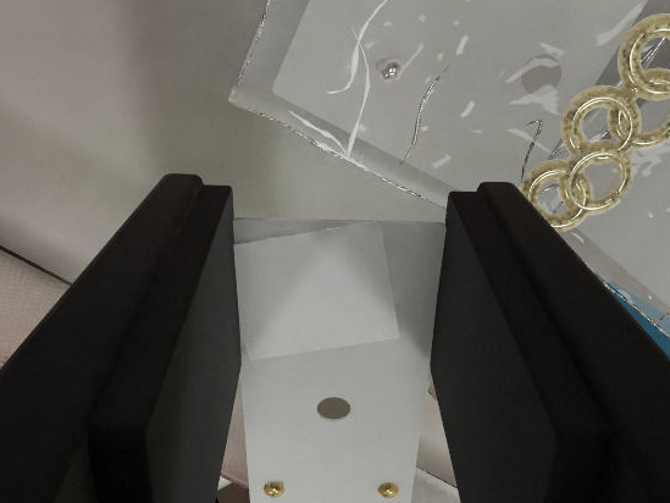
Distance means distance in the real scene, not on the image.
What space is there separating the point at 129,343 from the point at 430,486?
12.5 cm

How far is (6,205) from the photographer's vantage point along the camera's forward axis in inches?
5.62

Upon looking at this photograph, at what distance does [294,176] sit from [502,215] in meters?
0.075

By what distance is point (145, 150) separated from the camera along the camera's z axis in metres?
0.137

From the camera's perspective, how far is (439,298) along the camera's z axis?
7.7 cm

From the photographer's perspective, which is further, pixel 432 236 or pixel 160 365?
pixel 432 236

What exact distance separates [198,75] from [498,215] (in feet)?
0.267

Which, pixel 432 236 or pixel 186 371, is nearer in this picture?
pixel 186 371

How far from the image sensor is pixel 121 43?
5.13 inches

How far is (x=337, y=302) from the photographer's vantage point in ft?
0.258

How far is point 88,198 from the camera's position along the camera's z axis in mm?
141

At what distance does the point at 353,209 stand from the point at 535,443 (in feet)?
0.324

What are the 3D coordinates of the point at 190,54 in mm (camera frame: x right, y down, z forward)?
(-25, -35, 130)

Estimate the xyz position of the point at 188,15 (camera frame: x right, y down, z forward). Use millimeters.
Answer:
(-25, -40, 128)

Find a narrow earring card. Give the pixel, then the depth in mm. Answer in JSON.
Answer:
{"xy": [310, 426], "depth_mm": 90}

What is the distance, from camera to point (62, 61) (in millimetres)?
132

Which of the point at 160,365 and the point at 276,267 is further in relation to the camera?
the point at 276,267

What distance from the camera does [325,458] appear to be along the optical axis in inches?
3.65
